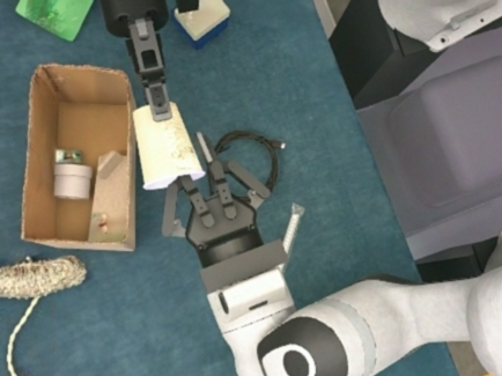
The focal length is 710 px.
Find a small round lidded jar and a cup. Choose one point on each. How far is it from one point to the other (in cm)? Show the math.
Small round lidded jar: at (63, 182), depth ≈ 103.2 cm
Cup: at (160, 162), depth ≈ 77.7 cm
Offset across the image ≈ 18.2 cm
Depth offset = 103.2 − 77.7 = 25.5 cm
Straight-line distance = √(offset across the image² + depth offset²) = √(18.2² + 25.5²) = 31.3 cm
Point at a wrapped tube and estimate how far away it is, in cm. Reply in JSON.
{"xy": [289, 240], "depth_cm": 110.8}
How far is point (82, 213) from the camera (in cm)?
108.0
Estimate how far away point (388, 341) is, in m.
0.728
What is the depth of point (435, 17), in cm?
110.6
